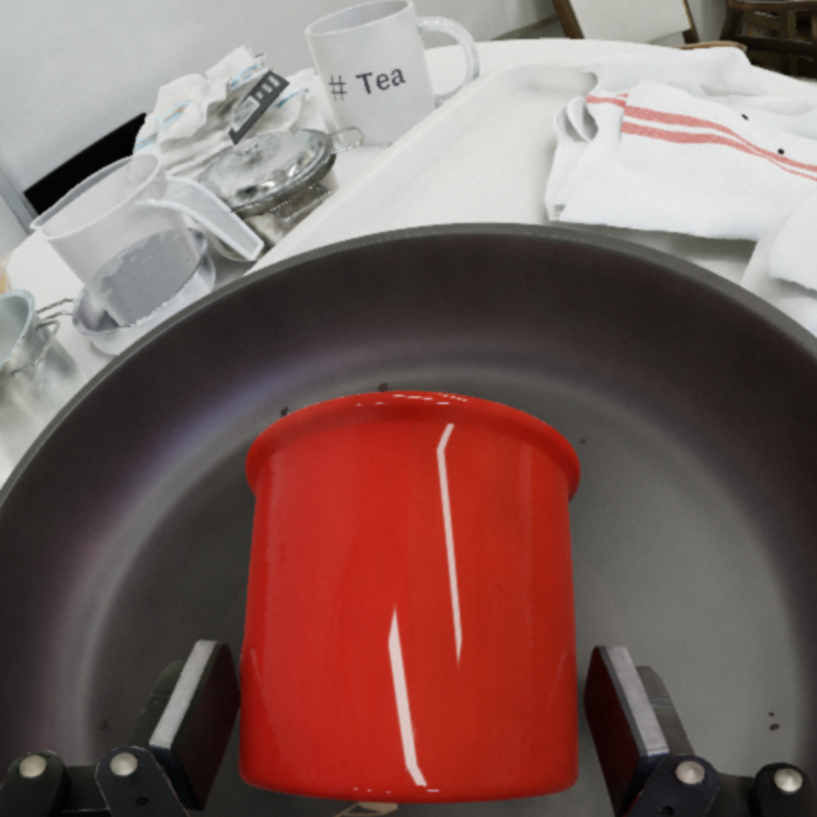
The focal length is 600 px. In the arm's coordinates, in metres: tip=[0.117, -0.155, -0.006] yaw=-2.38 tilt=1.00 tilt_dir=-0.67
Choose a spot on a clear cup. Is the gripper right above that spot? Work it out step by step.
Clear cup: at (115, 228)
Spot straight below the gripper: (435, 674)
Error right in the image ≈ -0.152 m
Error up in the image ≈ 0.196 m
Image right, in the arm's axes = (cos(yaw), sin(yaw)) = (cos(-2.38), sin(-2.38)) = (-0.724, -0.690)
Image up, in the arm's axes = (-sin(yaw), cos(yaw)) = (0.690, -0.724)
Move = error right × image right + error up × image up = -0.152 × (-0.724, -0.690) + 0.196 × (0.690, -0.724) = (0.245, -0.037) m
Target = tip + move = (0.117, -0.155) + (0.245, -0.037) = (0.362, -0.192) m
Length of the move = √(0.245² + (-0.037)²) = 0.248 m
Lined up (within 0.02 m)? 0.248 ≥ 0.02, so no
